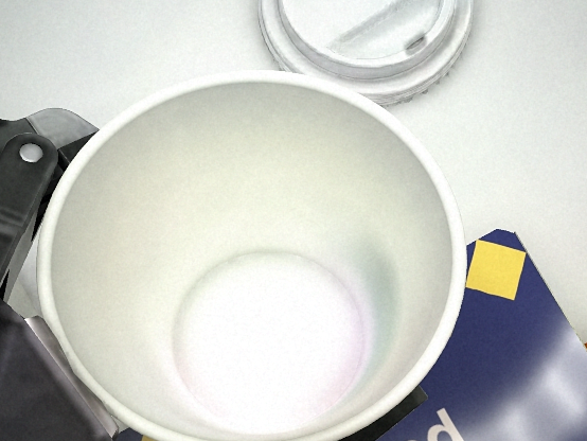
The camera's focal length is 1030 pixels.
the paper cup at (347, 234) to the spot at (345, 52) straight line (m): 0.144
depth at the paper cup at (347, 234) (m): 0.295
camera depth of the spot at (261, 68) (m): 0.434
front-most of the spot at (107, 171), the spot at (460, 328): spot at (107, 171)
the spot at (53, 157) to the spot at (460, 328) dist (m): 0.179
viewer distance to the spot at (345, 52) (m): 0.420
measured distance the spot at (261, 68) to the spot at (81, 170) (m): 0.216
